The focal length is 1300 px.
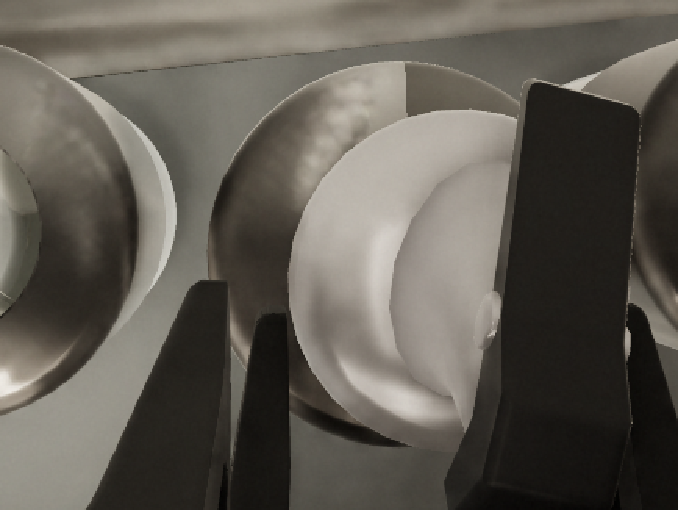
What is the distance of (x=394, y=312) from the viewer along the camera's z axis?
0.12 meters

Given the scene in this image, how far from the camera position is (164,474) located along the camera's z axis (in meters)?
0.09

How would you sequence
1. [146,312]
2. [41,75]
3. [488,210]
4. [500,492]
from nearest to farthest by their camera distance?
1. [500,492]
2. [488,210]
3. [41,75]
4. [146,312]

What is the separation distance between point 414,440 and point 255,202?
5.6 centimetres

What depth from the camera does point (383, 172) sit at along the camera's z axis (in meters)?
0.12

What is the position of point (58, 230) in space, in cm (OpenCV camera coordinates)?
(-3.7, -0.3, 17.2)

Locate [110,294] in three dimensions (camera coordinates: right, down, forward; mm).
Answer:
(-31, 5, 176)

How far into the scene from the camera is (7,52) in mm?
175

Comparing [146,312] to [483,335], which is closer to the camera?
[483,335]

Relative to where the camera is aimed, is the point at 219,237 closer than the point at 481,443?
No

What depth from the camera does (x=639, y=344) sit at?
14.8cm

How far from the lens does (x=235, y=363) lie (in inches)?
11.27

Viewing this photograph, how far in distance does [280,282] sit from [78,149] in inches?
1.28

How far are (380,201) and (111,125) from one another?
0.07 m

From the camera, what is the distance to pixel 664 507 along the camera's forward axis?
14.3 centimetres

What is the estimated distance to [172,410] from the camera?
9.7cm

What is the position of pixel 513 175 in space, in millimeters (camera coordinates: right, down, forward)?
(13, -6, 101)

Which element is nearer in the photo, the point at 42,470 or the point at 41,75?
the point at 41,75

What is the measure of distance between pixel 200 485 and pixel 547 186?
1.35 inches

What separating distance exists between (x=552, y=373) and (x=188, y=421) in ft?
0.09

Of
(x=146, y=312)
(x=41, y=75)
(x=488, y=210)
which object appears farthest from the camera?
(x=146, y=312)

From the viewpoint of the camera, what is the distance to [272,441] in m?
0.15
